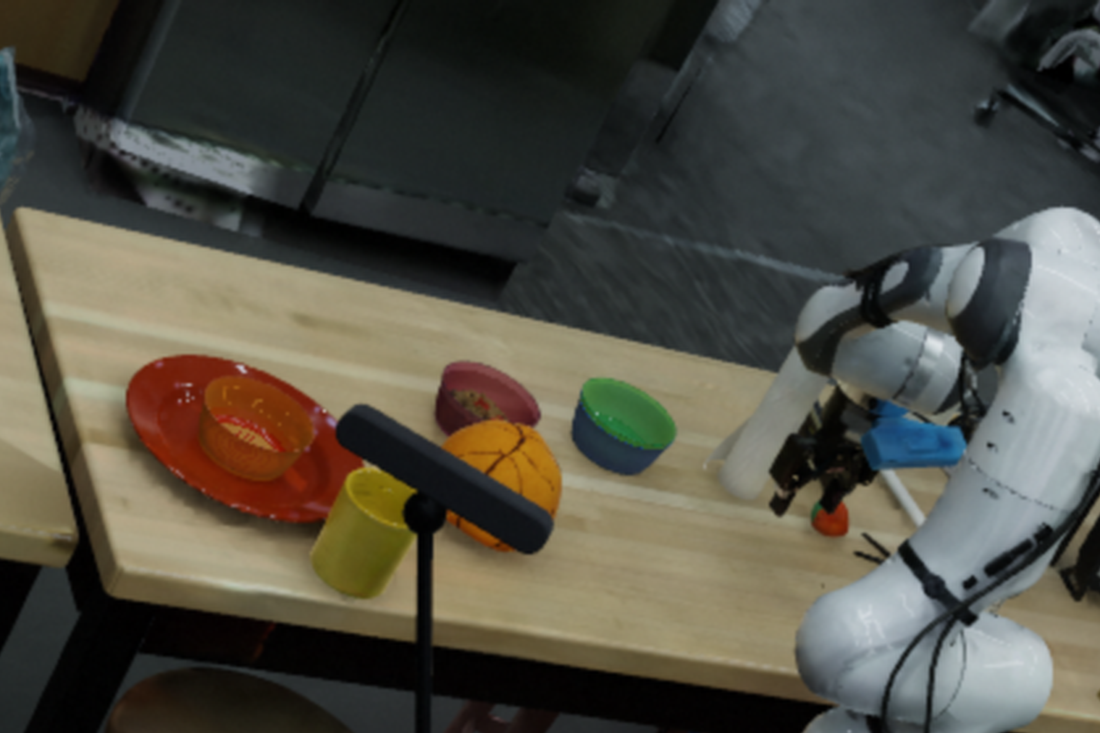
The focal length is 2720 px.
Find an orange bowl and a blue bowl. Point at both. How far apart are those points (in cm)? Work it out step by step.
Orange bowl: pixel (248, 445), depth ≈ 267.5 cm
Blue bowl: pixel (615, 450), depth ≈ 302.5 cm
Gap in the image plane ≈ 38.1 cm
Depth gap = 302.5 - 267.5 = 35.0 cm
Total distance = √(gap in the image plane² + depth gap²) = √(38.1² + 35.0²) = 51.7 cm
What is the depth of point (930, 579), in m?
2.35
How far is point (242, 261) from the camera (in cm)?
306.3
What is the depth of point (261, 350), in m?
2.93
